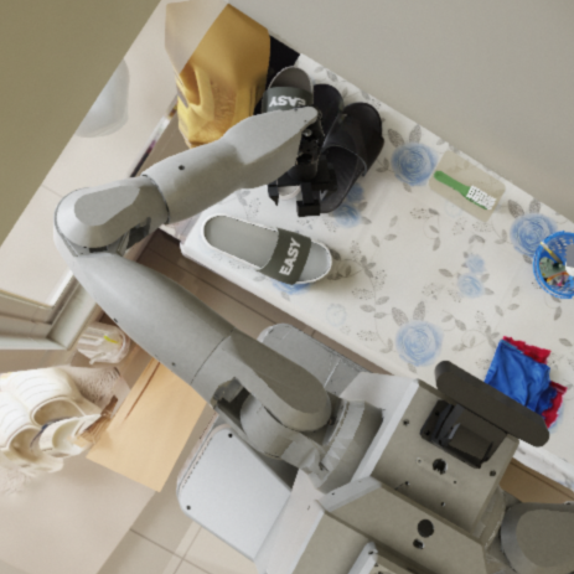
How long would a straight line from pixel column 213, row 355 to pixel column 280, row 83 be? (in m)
0.82

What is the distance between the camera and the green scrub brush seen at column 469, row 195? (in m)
2.00

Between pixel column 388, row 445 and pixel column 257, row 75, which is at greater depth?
pixel column 257, row 75

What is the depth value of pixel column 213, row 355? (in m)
1.35

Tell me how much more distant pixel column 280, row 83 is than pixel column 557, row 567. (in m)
0.60

